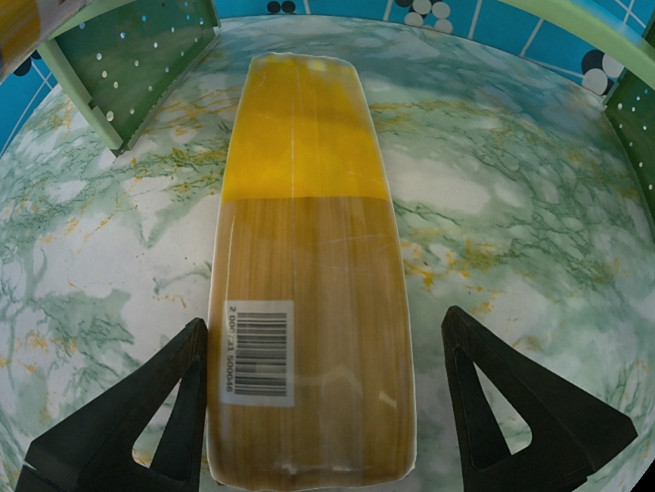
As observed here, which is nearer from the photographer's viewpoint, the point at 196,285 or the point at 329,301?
the point at 329,301

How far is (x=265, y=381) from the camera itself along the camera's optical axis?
0.088 metres

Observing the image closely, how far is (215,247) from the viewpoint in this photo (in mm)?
113

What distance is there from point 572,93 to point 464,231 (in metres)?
0.298

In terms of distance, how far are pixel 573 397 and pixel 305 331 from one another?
8.5cm

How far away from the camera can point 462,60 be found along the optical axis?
0.227 metres

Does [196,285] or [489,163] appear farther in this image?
[489,163]

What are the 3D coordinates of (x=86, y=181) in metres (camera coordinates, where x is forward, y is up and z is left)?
(0.168, 0.050, 0.196)

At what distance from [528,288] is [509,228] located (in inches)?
1.51

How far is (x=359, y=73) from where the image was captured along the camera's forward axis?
20.8 centimetres

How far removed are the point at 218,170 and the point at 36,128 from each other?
0.343 metres

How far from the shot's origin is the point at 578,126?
0.197 meters

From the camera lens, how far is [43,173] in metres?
0.176

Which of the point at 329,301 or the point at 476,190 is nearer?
the point at 329,301

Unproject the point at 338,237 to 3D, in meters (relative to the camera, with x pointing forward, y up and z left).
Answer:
(0.111, 0.003, -0.004)

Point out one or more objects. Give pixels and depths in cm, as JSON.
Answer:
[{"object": "yellow pasta bag", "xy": [287, 386], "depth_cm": 8.8}]

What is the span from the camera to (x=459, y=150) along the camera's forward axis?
0.570ft

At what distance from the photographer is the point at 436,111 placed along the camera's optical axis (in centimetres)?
18.9
